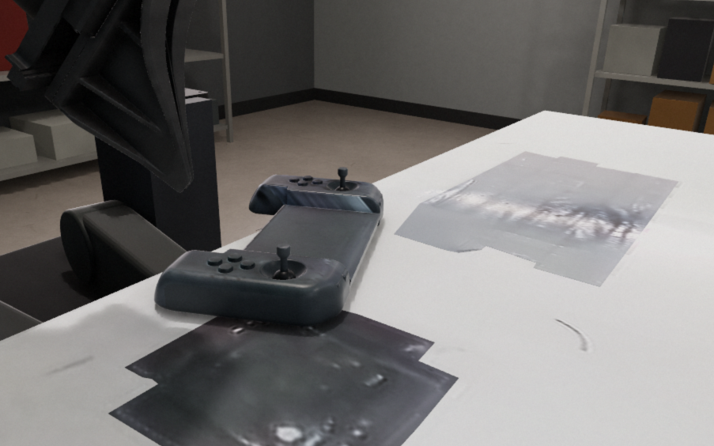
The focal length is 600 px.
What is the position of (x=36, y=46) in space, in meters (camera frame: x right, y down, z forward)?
(-0.162, -0.090, 0.314)

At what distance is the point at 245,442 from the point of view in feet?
0.913

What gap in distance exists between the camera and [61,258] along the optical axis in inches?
45.73

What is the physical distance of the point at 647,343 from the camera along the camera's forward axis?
0.363 metres

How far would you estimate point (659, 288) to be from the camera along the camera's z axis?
432 millimetres

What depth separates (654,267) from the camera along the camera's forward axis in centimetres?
46.5

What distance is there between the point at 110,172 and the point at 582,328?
899 millimetres

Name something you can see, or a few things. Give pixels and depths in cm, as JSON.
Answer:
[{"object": "black controller", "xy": [296, 288], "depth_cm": 36.3}]

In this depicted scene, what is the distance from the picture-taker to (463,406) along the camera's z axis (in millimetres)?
305

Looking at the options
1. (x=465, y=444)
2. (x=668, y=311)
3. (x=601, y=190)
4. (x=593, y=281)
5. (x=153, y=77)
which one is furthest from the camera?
(x=601, y=190)

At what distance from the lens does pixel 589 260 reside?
0.474m

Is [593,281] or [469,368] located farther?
[593,281]

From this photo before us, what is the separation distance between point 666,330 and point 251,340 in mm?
259

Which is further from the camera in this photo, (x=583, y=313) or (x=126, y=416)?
(x=583, y=313)

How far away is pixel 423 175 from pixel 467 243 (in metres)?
0.191

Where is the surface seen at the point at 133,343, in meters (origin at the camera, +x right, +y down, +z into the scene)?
(-0.129, 0.070, 0.352)

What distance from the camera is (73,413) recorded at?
0.295 metres

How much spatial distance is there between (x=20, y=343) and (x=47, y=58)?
160mm
